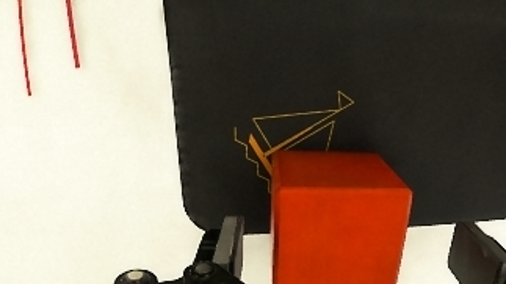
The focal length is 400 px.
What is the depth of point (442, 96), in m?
0.179
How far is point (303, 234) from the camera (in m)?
0.142
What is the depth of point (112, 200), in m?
0.193
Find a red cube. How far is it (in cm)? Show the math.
Location: (342, 256)
Endpoints: (271, 226), (407, 229)
Apparent size = √((407 − 271)² + (229 − 226)²) = 136 px
True size ≈ 5.0 cm
Depth = focal length × true size / apparent size = 400 × 5.0 / 136 = 14.7 cm
